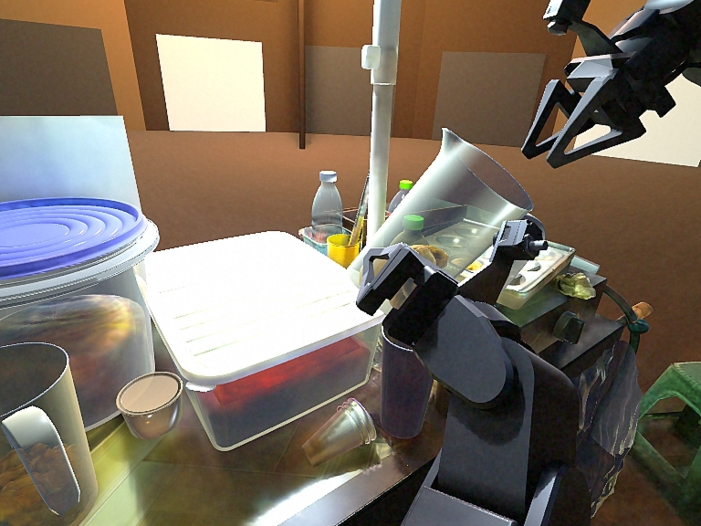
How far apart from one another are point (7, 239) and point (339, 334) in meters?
0.402

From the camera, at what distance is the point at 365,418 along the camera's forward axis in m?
0.468

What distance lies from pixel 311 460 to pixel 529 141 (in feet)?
1.436

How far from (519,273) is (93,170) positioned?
0.708 m

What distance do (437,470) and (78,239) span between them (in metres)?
0.455

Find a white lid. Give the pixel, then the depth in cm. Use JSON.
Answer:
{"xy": [238, 313], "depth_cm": 51.7}

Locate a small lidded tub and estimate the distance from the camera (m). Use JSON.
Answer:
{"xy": [150, 393], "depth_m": 0.494}

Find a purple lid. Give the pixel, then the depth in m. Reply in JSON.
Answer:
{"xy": [29, 235], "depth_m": 0.456}

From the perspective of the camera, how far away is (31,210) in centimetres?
53.6

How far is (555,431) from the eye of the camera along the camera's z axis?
22.5 centimetres

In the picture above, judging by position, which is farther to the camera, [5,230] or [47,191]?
[47,191]

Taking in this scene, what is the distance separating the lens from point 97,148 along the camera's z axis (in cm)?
59.2

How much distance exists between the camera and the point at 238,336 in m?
0.467

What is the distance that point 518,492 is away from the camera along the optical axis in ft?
0.656

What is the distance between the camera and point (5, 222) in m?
0.490

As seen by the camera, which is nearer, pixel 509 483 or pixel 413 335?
pixel 509 483

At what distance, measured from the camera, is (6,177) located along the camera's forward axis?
542 millimetres

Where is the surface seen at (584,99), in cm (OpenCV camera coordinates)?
(21.4, -15.0, 34.8)

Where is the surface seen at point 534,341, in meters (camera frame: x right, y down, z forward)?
(0.301, 0.129, 0.622)

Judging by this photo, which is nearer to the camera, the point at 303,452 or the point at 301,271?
the point at 303,452
